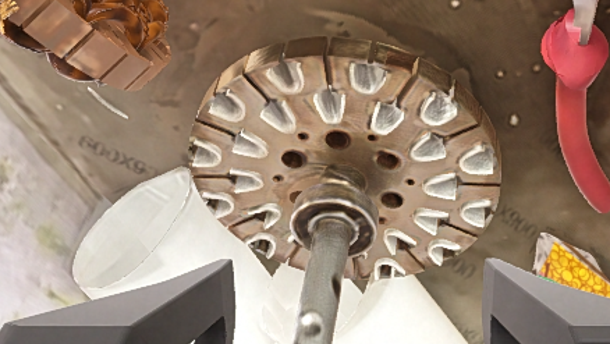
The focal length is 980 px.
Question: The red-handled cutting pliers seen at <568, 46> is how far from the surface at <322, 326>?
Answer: 14.3cm

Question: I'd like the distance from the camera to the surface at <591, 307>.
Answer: Somewhere near 14.3cm.

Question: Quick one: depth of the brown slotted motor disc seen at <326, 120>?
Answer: Somewhere near 40.1cm.

